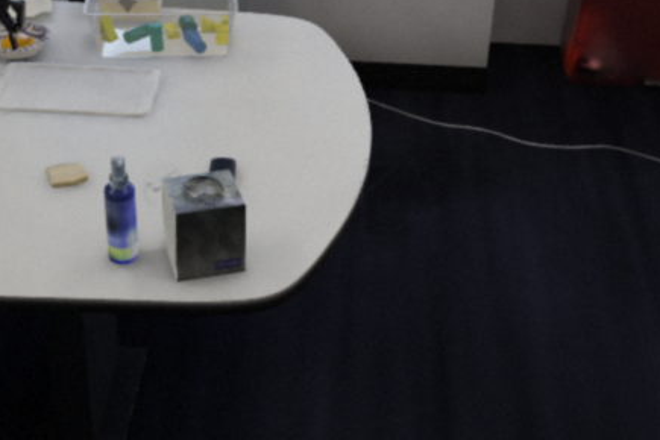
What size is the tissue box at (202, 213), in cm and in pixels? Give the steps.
Physical span: about 17.1 cm
Edges: (197, 173), (212, 275)
Apparent span = sqrt((212 - 197)^2 + (275 - 173)^2) = 103 px
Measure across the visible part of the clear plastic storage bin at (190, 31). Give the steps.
Physical span: about 30.9 cm
Edges: (88, 17), (233, 17)
Apparent span = 233 - 88 = 145 px
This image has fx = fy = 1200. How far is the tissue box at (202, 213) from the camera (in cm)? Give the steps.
Distance = focal length * physical span / apparent span = 1200 * 17.1 / 103 = 199.2 cm
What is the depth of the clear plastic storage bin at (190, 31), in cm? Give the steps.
Distance = focal length * physical span / apparent span = 1200 * 30.9 / 145 = 255.7 cm
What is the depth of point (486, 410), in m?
2.75
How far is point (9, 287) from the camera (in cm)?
192.3
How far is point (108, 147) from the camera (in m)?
2.30
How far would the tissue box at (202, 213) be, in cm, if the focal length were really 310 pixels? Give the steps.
Distance = focal length * physical span / apparent span = 310 * 17.1 / 103 = 51.5 cm
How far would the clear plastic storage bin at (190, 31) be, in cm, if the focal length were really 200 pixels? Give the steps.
Distance = focal length * physical span / apparent span = 200 * 30.9 / 145 = 42.6 cm
